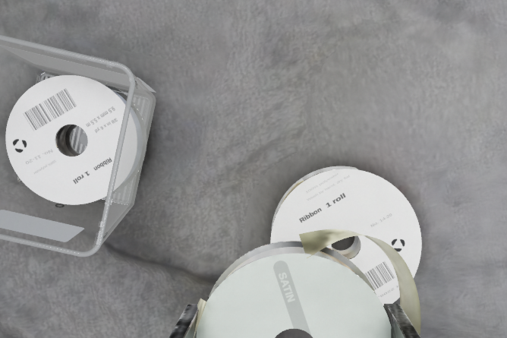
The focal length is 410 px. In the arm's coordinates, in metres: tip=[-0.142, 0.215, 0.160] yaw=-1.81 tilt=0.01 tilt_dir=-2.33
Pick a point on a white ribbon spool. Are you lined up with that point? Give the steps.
White ribbon spool: pixel (81, 101)
Spot straight below the gripper: (288, 264)
Gap right in the image ~ -0.130 m
Gap up in the image ~ 0.104 m
Image right, in the arm's axes = (cos(yaw), sin(yaw)) = (cos(-1.81), sin(-1.81)) = (-0.237, -0.972)
Image up, in the arm's axes = (-sin(yaw), cos(yaw)) = (0.972, -0.237)
Move = gap right * image right + gap up * image up = -0.130 * (-0.237, -0.972) + 0.104 * (0.972, -0.237) = (0.132, 0.102) m
New position = tip + move = (-0.142, 0.215) + (0.132, 0.102) = (-0.010, 0.317) m
Distance to move = sqrt(0.132**2 + 0.102**2) = 0.167 m
Lined up (within 0.02 m)? 0.167 >= 0.02, so no
